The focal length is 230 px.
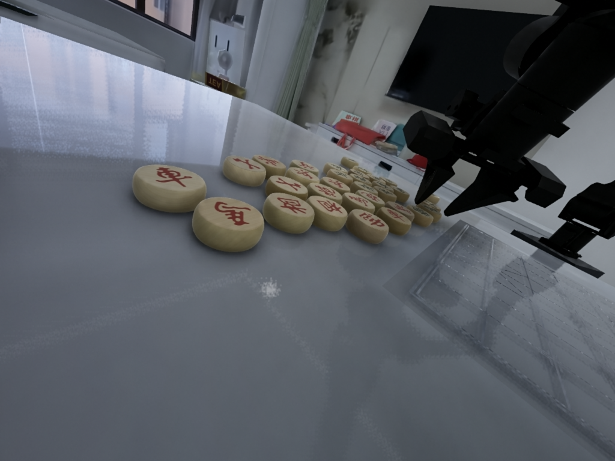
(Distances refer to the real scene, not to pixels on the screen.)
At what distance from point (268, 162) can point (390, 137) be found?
74.17 inches

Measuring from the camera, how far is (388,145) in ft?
5.661

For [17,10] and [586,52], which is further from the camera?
[17,10]

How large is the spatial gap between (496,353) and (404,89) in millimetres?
2103

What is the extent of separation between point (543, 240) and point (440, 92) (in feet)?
4.807

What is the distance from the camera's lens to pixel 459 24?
1475 mm

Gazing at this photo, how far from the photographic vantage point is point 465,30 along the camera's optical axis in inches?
57.42

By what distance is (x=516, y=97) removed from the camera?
216mm

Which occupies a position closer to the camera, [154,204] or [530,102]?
[154,204]

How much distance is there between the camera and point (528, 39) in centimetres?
23.5

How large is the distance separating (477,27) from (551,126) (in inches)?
73.64

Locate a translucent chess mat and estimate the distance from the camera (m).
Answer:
(545, 321), 0.177 m

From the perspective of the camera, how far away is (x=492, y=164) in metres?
0.261

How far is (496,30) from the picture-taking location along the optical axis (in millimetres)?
1359

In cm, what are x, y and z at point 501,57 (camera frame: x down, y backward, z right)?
(-103.4, -136.1, 115.6)

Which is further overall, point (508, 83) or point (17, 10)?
point (508, 83)

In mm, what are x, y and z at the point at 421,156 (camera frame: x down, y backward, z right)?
(-498, -1543, 774)

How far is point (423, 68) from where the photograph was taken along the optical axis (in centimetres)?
165.0

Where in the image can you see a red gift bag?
[356, 133]
